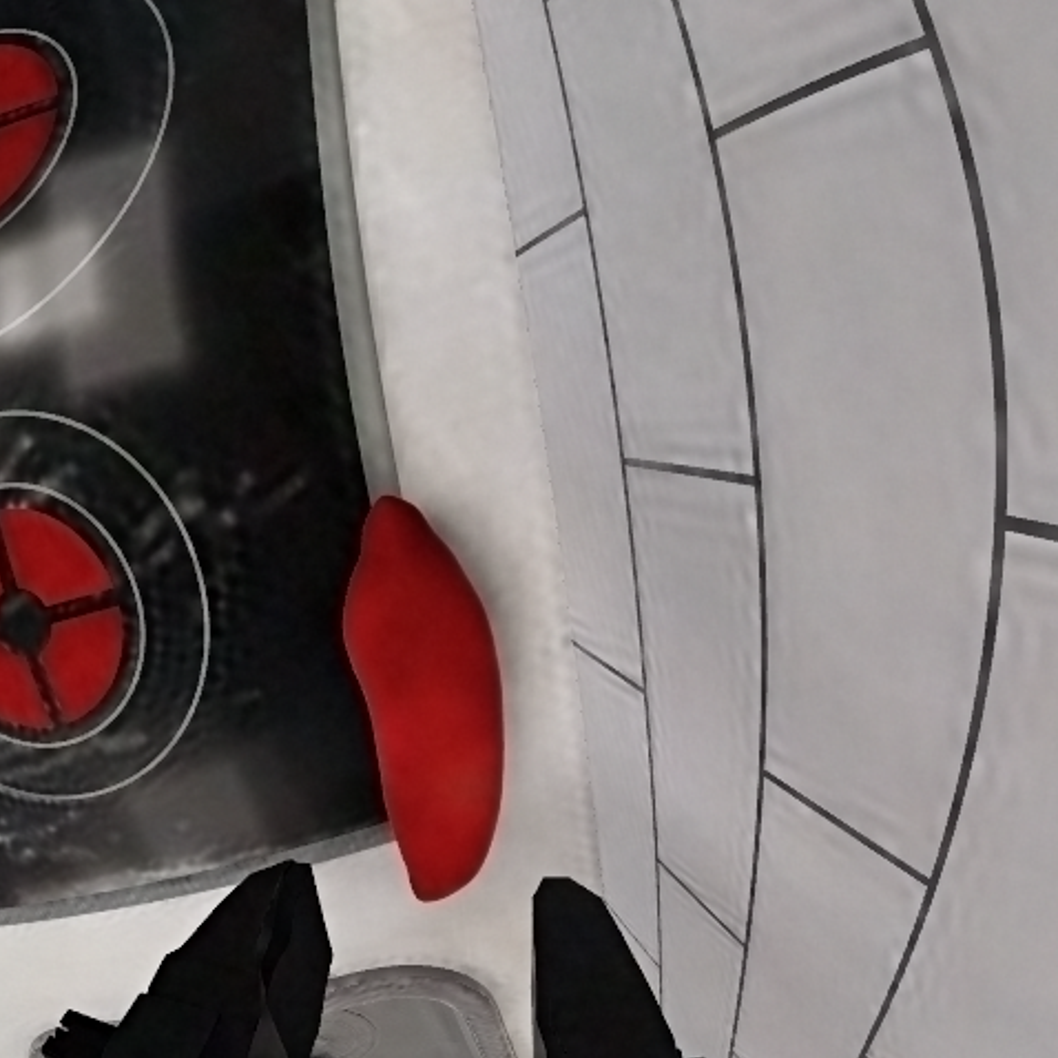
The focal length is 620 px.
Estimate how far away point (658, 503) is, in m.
0.108
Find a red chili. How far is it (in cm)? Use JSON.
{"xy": [428, 600], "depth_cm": 11.4}
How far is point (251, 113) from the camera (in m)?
0.101
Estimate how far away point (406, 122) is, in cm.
11.8
